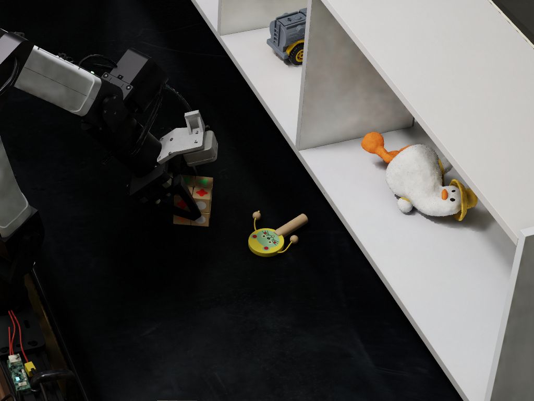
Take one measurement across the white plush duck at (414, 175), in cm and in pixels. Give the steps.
True size ≈ 7.8 cm
Edge pixels: (393, 193), (438, 157)
Size in the image = sqrt((438 - 393)^2 + (193 - 157)^2) = 58 px
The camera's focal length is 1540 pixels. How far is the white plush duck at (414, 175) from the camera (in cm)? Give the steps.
Depth = focal length * true size / size in the image = 1540 * 7.8 / 58 = 207.1 cm
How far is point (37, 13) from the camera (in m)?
2.588
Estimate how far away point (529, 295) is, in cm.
168.3
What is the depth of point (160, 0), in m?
2.642
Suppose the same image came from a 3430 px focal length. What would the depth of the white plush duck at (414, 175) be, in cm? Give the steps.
Depth = focal length * true size / size in the image = 3430 * 7.8 / 58 = 461.3 cm
